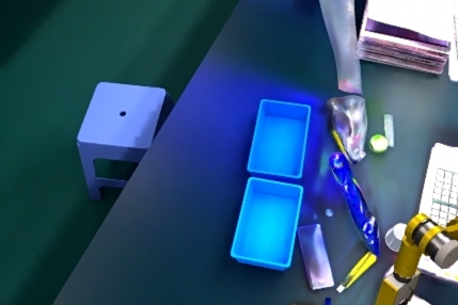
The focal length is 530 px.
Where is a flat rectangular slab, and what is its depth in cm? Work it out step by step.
Position in the image: (316, 267)
Endpoints: (308, 225), (321, 287)
Apparent size = √((321 - 308)² + (287 - 225)²) = 63 px
Real size ≈ 18.0 cm
Distance = focal length · real size / apparent size = 530 · 18.0 / 63 = 151.4 cm
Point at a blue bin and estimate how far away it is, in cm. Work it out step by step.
Position in the image: (274, 154)
Endpoints: (253, 137), (305, 145)
Apparent size = √((305 - 253)² + (145 - 137)²) = 53 px
Real size ≈ 16.5 cm
Distance = focal length · real size / apparent size = 530 · 16.5 / 53 = 165.0 cm
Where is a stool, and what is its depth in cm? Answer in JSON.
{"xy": [128, 138], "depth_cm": 209.3}
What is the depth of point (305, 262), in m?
1.49
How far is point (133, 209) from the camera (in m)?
1.58
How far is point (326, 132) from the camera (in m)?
1.75
